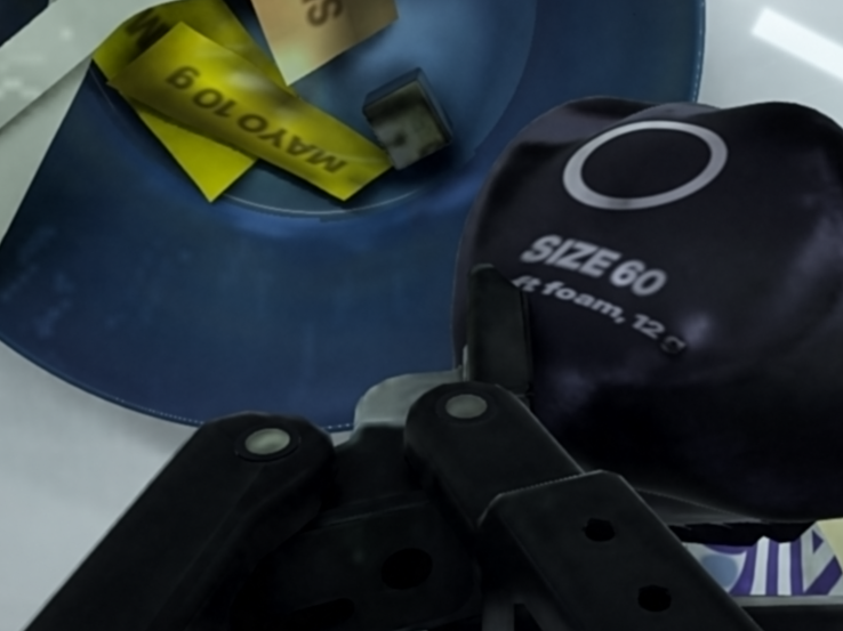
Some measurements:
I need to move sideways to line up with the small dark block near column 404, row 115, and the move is 4 centimetres left.
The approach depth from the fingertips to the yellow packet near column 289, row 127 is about 15 centimetres.
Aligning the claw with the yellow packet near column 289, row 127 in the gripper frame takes 7 centimetres left and 1 centimetre down.
